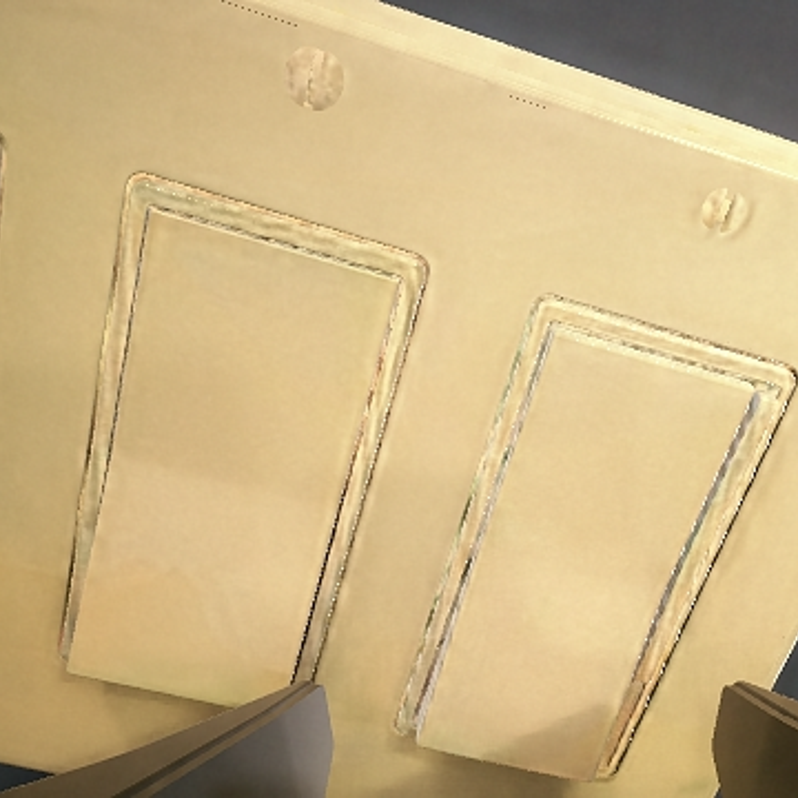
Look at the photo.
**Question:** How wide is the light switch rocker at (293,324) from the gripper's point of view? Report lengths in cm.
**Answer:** 2.8

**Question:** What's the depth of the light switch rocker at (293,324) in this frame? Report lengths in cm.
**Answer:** 10.0

